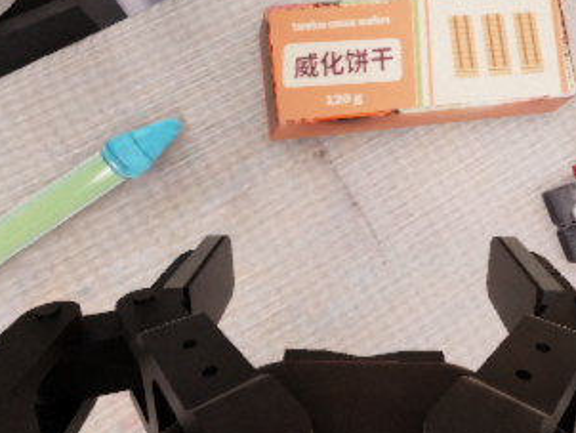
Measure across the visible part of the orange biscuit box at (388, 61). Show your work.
Real span ≈ 23.0 cm
Edge pixels: (261, 74), (569, 43)
Apparent span = sqrt((569 - 261)^2 + (74 - 43)^2) = 310 px
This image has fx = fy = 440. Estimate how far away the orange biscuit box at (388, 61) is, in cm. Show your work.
Depth = focal length * real span / apparent span = 440 * 23.0 / 310 = 32.6 cm
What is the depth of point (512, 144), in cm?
35.2
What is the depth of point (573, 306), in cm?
9.8
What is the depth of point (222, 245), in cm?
13.5
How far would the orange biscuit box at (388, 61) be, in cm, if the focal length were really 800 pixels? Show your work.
Depth = focal length * real span / apparent span = 800 * 23.0 / 310 = 59.4 cm
